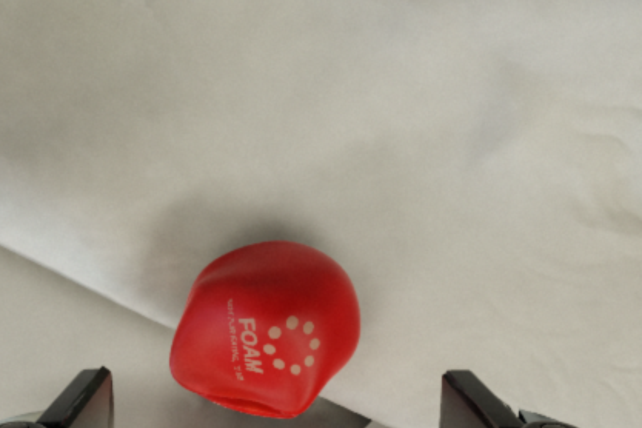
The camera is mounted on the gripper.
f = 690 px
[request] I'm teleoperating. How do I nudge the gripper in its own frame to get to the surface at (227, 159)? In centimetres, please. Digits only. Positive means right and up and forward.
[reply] -1.6, 6.0, 6.5
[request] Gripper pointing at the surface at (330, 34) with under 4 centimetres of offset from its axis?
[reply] No.
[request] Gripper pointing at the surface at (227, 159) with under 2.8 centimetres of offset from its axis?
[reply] No.
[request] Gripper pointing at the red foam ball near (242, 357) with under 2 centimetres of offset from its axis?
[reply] Yes.
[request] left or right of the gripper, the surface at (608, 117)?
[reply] right
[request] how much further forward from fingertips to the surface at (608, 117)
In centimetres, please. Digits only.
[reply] 6.4
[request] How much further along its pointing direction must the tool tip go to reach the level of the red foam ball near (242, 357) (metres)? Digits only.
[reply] 0.026
